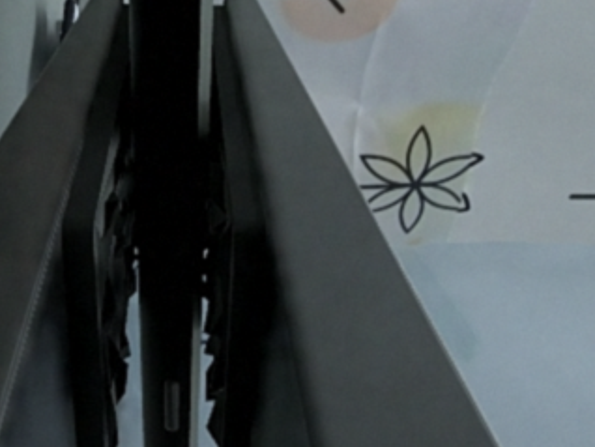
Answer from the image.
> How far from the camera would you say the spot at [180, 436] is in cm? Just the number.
7.8
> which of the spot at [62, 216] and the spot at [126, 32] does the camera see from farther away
spot at [126, 32]
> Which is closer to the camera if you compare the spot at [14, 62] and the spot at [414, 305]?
spot at [414, 305]
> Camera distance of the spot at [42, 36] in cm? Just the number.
37.9
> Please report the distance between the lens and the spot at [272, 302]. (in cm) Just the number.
4.0
